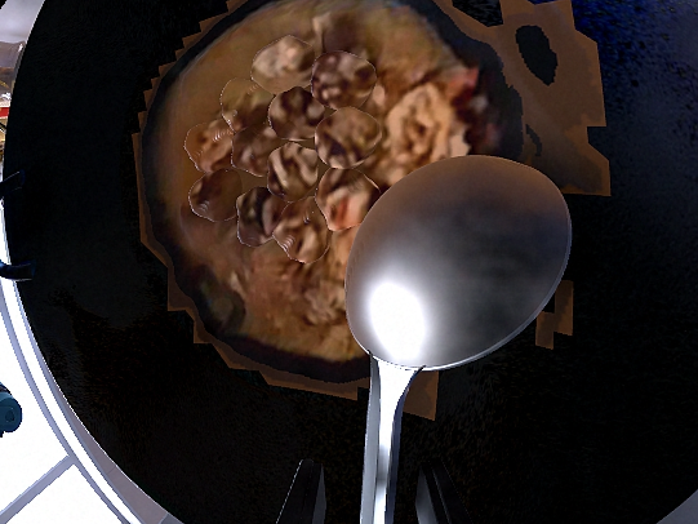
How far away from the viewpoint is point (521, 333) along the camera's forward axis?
0.108m

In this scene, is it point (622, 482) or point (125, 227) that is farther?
point (125, 227)

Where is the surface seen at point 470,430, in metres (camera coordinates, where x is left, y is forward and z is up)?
(-0.052, 0.111, -0.072)

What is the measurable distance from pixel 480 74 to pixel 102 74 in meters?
0.226

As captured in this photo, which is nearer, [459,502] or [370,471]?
[459,502]

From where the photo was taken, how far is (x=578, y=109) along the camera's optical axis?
8.3 centimetres

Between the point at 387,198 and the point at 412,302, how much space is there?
0.127 feet

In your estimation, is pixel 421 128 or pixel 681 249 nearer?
pixel 681 249

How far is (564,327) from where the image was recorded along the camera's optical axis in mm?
95

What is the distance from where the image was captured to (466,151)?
0.118 meters

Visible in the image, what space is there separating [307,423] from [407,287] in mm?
113

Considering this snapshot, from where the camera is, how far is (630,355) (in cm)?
7.2

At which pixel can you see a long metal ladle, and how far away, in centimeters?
[413,284], 7.8 centimeters

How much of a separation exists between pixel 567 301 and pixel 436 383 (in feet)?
0.220

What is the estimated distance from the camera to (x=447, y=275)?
0.073m

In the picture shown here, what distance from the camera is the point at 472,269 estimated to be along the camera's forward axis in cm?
7.0

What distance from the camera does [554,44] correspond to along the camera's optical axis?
79mm

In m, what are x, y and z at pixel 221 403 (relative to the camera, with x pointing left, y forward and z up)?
(0.078, 0.162, -0.085)
